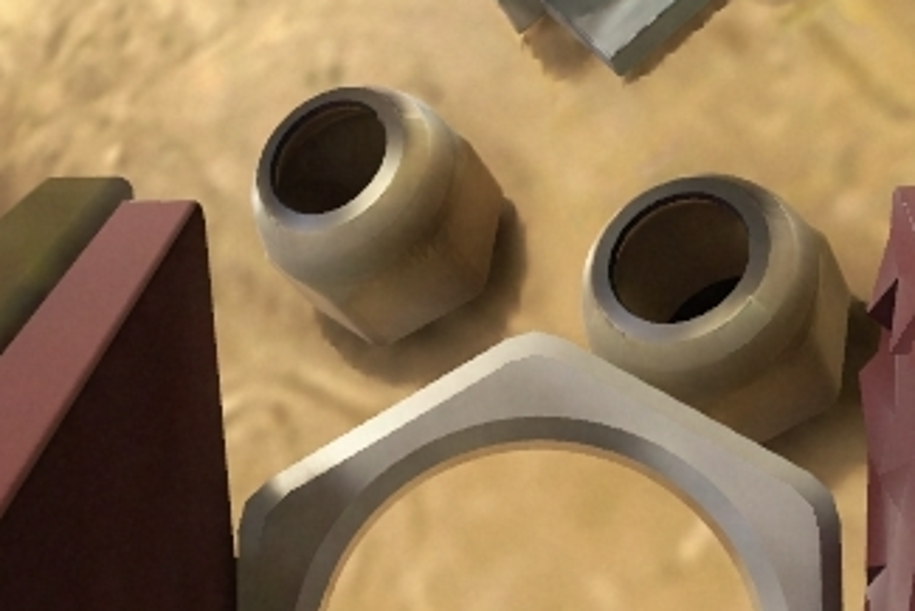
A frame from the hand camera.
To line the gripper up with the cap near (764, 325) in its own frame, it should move 3 centimetres to the right and 4 centimetres down.
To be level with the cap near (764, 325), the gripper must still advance 13 centimetres.
